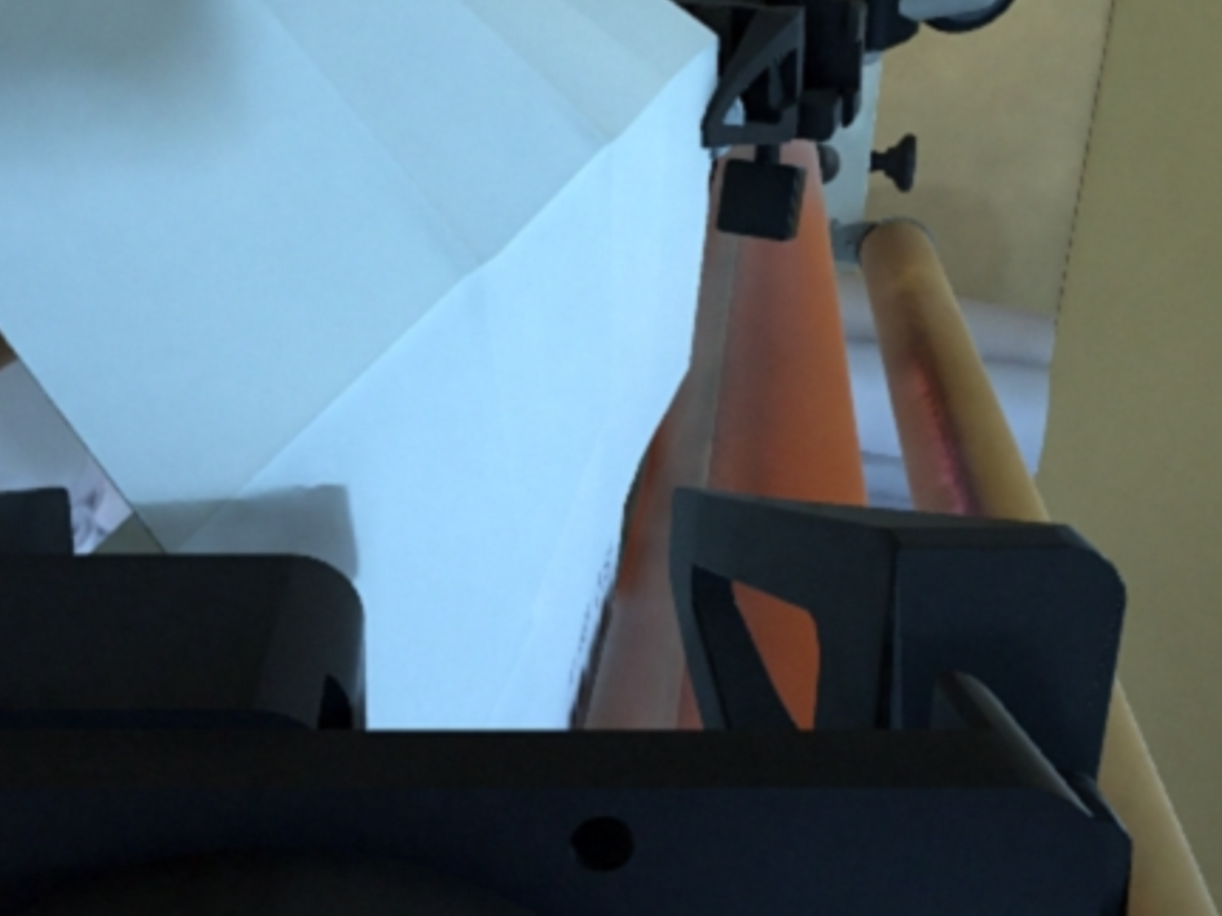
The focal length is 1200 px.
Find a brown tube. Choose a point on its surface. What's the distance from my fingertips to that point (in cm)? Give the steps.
Where the fingertips would meet: at (371, 529), depth ≈ 17.9 cm
Brown tube: at (959, 409), depth ≈ 95.9 cm
Forward = object depth − fingertip depth = 95.9 − 17.9 = 78.0 cm
Right of the fingertips ≈ 42.6 cm
Down from the fingertips ≈ 5.7 cm
Straight-line distance = √(forward² + right² + down²) = √(78.0² + 42.6² + 5.7²) = 89.1 cm
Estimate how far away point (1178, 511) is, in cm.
180.7
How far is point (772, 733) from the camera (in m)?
0.077
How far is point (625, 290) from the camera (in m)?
0.408
